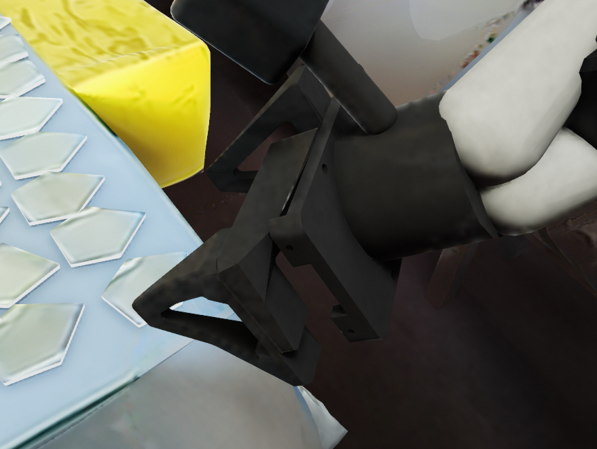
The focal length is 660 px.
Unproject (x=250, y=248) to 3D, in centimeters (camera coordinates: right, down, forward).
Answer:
(-1.5, 0.8, 21.5)

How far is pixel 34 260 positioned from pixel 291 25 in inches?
10.00

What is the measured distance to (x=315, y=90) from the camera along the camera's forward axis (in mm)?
305

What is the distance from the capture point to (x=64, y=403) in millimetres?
343

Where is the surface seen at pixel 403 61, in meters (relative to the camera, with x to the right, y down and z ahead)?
(0.173, -0.267, 1.072)

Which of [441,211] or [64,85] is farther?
[64,85]

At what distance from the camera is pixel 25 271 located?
38.0cm

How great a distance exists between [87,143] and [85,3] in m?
0.208

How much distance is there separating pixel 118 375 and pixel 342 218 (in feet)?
0.604

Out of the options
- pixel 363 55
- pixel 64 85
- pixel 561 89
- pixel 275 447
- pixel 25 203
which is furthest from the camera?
pixel 363 55

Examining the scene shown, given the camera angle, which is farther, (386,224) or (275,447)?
(275,447)

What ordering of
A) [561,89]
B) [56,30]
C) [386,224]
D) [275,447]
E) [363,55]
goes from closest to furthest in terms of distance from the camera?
[561,89]
[386,224]
[275,447]
[56,30]
[363,55]

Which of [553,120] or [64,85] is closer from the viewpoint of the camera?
[553,120]

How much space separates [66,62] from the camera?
53.6cm

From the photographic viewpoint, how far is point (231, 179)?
339mm

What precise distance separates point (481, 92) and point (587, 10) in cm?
4.0

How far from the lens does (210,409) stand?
0.355 m

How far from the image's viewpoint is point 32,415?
33.7 centimetres

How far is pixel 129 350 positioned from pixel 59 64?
280 mm

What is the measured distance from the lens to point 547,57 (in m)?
0.207

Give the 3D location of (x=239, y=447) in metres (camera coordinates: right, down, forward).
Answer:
(-0.031, 0.118, 0.355)

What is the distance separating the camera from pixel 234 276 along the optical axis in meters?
0.214

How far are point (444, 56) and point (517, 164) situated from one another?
2.726ft
